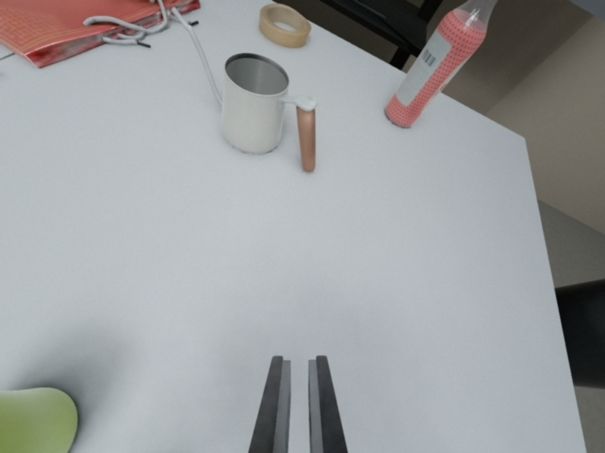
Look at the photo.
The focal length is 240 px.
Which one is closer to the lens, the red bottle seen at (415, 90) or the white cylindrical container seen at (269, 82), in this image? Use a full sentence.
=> Looking at the red bottle seen at (415, 90) and the white cylindrical container seen at (269, 82), the camera sits closer to the white cylindrical container.
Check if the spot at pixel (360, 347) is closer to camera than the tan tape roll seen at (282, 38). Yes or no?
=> yes
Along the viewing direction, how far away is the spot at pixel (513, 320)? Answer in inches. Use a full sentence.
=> The distance from the camera to the spot at pixel (513, 320) is 12.6 inches.
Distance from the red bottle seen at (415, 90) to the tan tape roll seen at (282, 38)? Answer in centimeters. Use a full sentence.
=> Measured in 3D, the distance from the tan tape roll seen at (282, 38) to the red bottle seen at (415, 90) is 26.2 centimeters.
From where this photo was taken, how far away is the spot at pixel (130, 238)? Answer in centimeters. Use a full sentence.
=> The spot at pixel (130, 238) has a depth from the camera of 23.7 centimeters.
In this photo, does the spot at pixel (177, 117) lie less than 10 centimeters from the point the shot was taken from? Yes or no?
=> no
